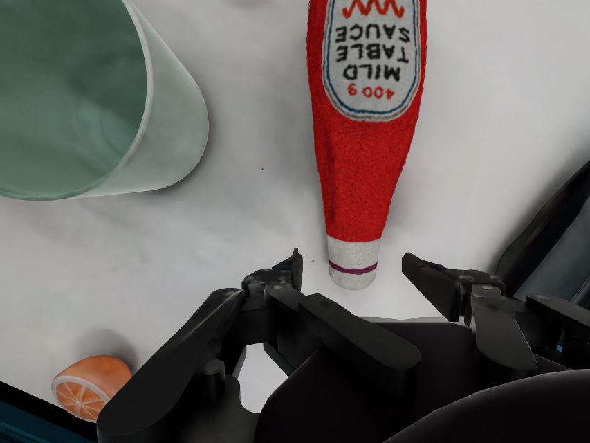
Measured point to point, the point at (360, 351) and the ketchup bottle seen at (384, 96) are 12.2 centimeters apart.
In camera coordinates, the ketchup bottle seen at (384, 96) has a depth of 12.1 centimeters.
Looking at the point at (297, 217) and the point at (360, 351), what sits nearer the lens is the point at (360, 351).
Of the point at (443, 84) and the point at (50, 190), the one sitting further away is the point at (443, 84).
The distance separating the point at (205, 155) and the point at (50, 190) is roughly 9.5 centimeters.
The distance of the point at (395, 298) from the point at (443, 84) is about 18.8 centimeters.
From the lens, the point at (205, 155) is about 20.9 centimeters away.
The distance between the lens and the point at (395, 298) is 21.1 centimeters.
